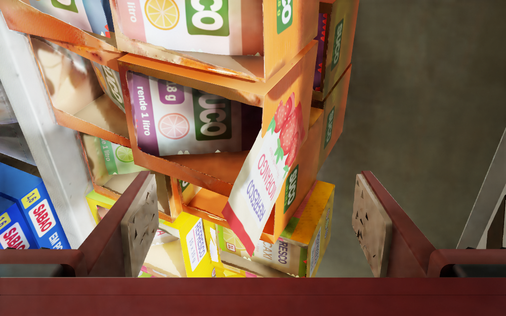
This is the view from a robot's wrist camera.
How far do you have to raise or lower the gripper, in its own frame, to point straight at the spot at (168,274)? (in centimetres)
=> down 21.5
From the wrist camera view, how far is the spot at (204,142) from the fingertips? (in centimetres) Number only.
=> 17.1
Is the gripper currently to the right of the spot at (168,274), so that it must move left? Answer yes or no.
=> Yes
